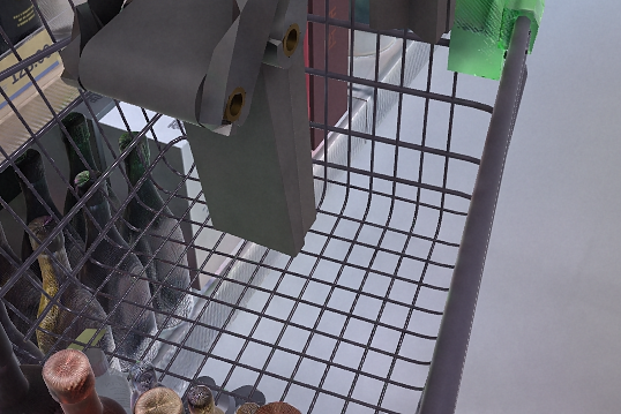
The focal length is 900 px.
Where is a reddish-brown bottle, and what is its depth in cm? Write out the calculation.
Pixel: (73, 371)
Edges: (60, 404), (95, 379)
Size in the image = √((95 - 60)² + (404 - 379)²) = 43 px
True size ≈ 2.4 cm
Distance from the camera = focal length · true size / size in the image = 900 · 2.4 / 43 = 50.2 cm
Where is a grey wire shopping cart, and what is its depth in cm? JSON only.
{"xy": [472, 43], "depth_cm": 68.0}
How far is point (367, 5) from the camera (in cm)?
165.5
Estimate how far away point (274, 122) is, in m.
0.176
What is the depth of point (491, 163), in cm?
41.3
